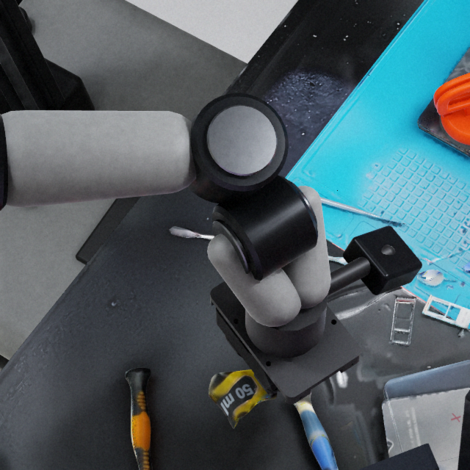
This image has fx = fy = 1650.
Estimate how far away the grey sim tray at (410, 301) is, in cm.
136.3
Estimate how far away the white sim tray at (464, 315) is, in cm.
140.2
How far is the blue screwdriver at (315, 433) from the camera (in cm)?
121.6
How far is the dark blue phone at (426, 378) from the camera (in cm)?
127.5
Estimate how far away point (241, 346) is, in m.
1.190
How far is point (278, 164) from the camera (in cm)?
105.6
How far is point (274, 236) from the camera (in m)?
1.075
